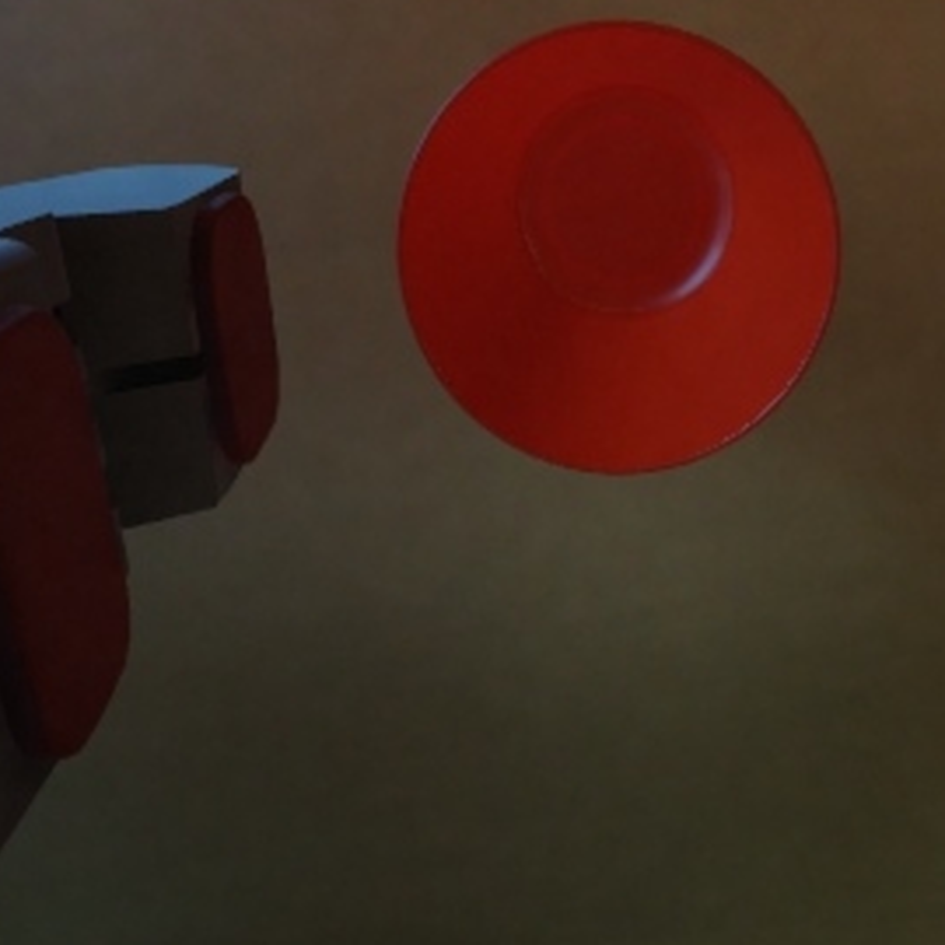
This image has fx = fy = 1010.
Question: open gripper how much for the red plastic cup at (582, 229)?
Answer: The red plastic cup at (582, 229): about 3.2 inches.

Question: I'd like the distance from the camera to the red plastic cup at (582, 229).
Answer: About 10.1 inches from the camera.

